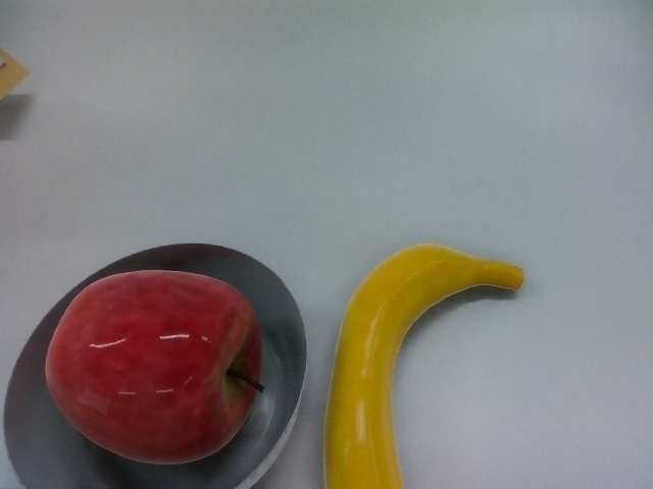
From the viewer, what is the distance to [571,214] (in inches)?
11.05

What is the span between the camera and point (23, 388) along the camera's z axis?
17.8 centimetres

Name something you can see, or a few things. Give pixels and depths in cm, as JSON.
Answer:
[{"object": "yellow banana", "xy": [394, 287], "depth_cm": 20.7}, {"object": "red apple", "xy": [141, 344], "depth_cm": 14.8}]

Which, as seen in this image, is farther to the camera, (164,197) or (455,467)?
(164,197)

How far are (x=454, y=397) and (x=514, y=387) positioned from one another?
30 mm

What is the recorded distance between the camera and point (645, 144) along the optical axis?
31.8 centimetres

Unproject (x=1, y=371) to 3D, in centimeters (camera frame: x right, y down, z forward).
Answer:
(-16.8, 6.6, 22.8)

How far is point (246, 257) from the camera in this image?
20.8 cm

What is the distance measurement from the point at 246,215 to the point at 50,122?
0.647 ft

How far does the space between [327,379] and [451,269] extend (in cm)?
8.4

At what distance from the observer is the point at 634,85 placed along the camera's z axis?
1.186ft

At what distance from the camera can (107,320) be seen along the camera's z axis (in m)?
0.155

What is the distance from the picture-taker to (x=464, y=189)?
0.296m

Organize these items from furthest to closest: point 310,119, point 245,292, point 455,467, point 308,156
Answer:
point 310,119 → point 308,156 → point 245,292 → point 455,467

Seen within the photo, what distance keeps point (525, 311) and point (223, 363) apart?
16.6cm

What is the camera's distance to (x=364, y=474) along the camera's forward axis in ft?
0.523

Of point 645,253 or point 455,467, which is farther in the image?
point 645,253

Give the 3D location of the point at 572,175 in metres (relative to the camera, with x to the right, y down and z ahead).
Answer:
(0.168, -0.047, 0.301)
